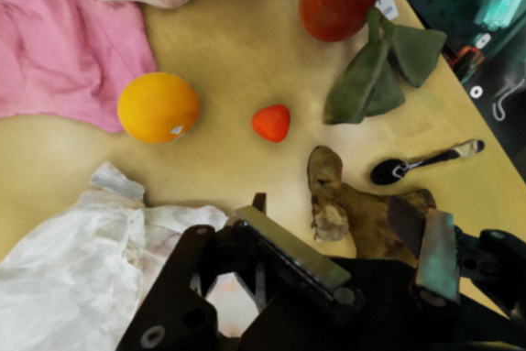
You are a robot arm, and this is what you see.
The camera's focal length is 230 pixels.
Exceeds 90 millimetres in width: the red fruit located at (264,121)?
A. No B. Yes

A.

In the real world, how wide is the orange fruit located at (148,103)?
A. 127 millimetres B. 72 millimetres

B.

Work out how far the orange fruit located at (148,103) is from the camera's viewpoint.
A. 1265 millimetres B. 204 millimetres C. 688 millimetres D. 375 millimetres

B.

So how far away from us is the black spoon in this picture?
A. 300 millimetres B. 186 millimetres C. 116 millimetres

A.

